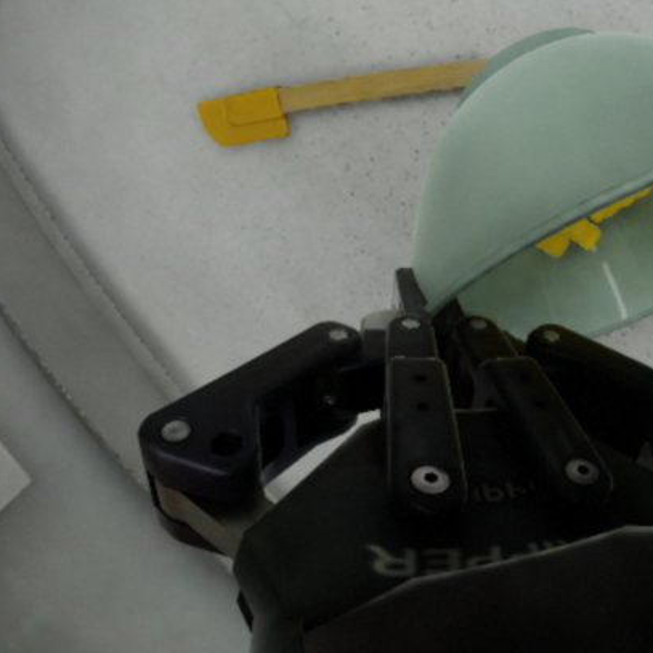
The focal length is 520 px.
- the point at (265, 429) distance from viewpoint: 11.6 centimetres.
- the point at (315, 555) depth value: 7.1 centimetres.
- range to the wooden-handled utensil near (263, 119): 31.9 centimetres.
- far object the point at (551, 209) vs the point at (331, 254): The point at (331, 254).
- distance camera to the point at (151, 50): 33.3 centimetres.
